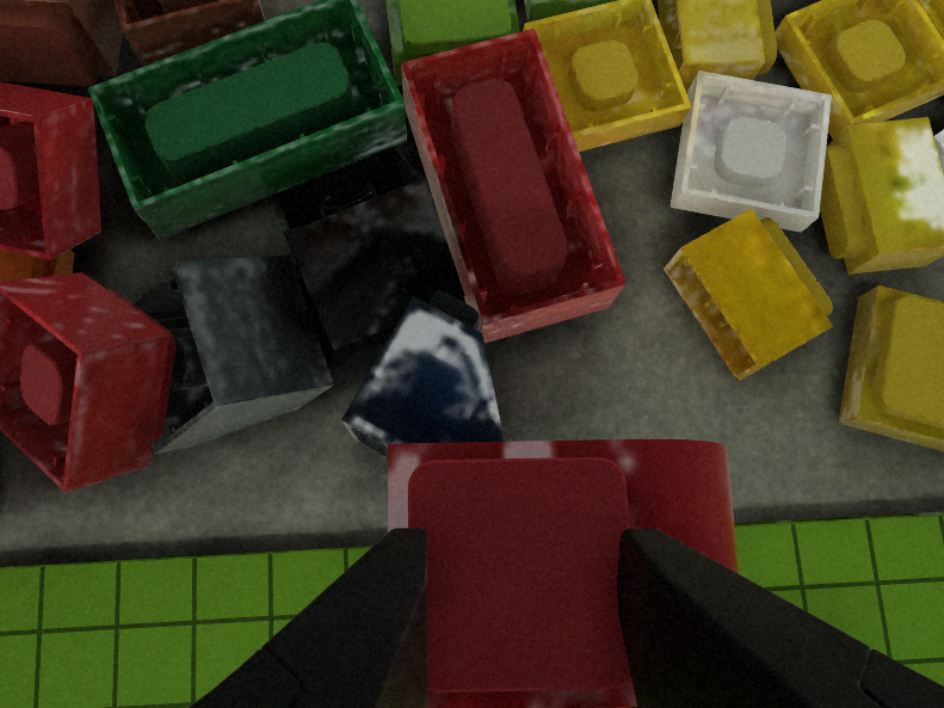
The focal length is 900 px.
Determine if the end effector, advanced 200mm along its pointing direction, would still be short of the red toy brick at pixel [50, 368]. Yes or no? No.
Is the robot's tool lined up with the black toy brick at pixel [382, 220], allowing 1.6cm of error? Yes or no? No.
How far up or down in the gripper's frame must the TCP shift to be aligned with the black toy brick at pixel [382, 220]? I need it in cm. Move 2.8cm up.
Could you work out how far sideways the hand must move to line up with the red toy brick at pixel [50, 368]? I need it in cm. Looks like 8.3cm left.
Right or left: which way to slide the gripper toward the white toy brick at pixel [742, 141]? That's right.
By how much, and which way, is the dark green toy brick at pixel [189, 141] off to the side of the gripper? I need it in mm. I'd say 62mm left.
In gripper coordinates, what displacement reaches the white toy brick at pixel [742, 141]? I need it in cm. Go 6.5cm right, 4.3cm up and 12.0cm forward.
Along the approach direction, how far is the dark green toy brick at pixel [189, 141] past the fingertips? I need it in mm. Close to 109mm.
